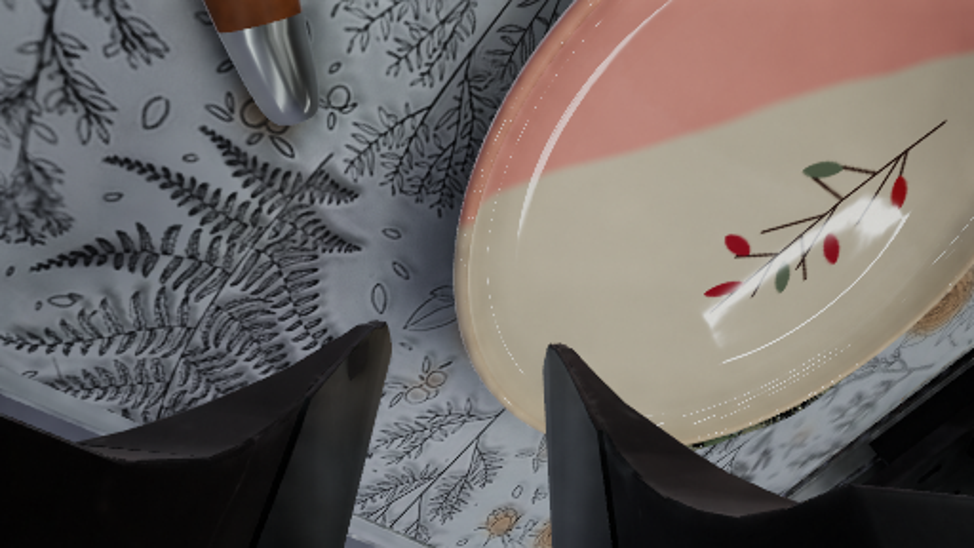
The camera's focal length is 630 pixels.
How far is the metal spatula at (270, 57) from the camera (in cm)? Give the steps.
Physical size ≈ 2.1 cm
Opposite edges: (234, 66), (311, 48)
Size in the image = √((311 − 234)² + (66 − 48)²) = 79 px
Depth = focal length × physical size ÷ size in the image = 630 × 2.1 ÷ 79 = 16.7 cm
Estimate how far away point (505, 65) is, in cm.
19.7
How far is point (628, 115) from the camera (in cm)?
17.3
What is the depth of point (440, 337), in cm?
24.4
